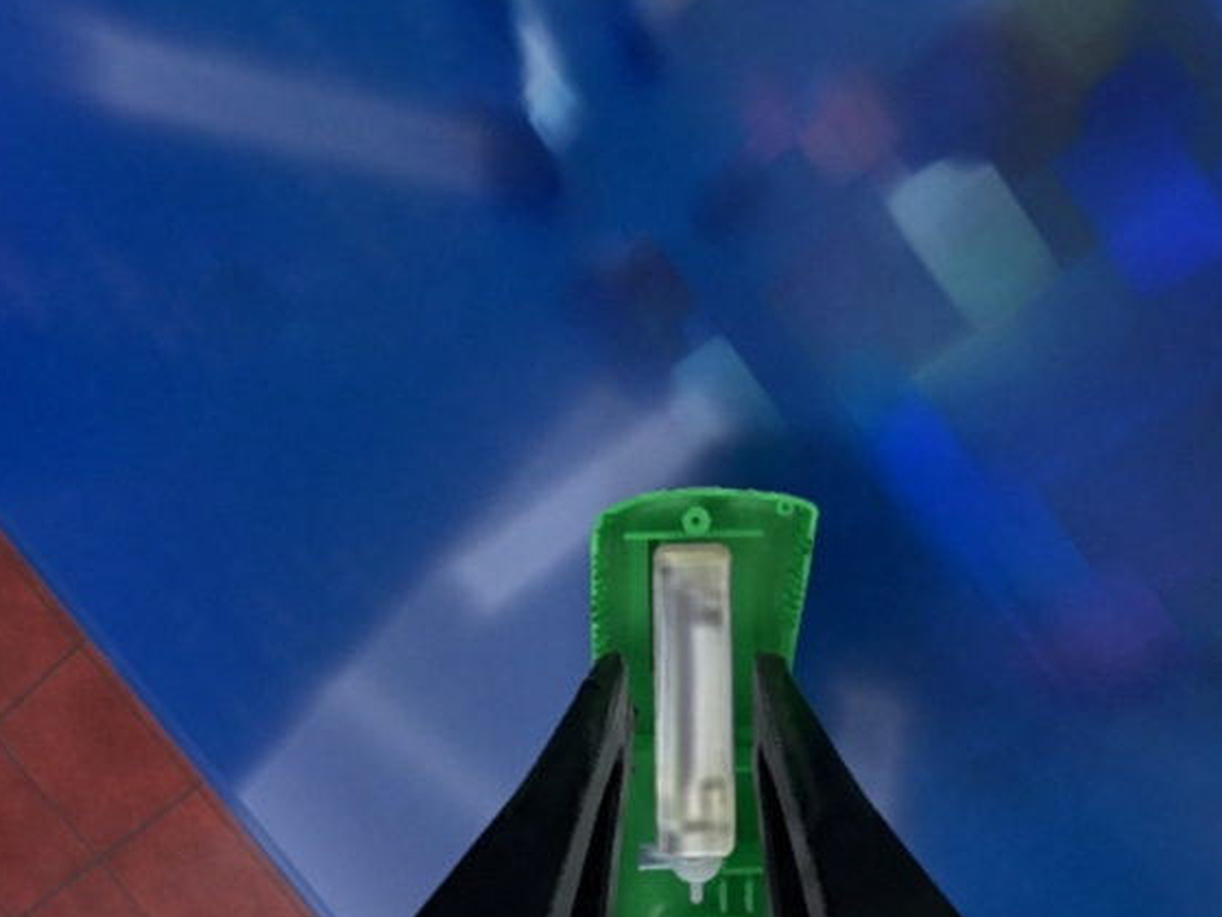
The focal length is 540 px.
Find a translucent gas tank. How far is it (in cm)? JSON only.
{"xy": [681, 791], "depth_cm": 9.5}
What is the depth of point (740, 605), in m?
0.11
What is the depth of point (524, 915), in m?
0.05
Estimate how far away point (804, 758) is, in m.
0.07
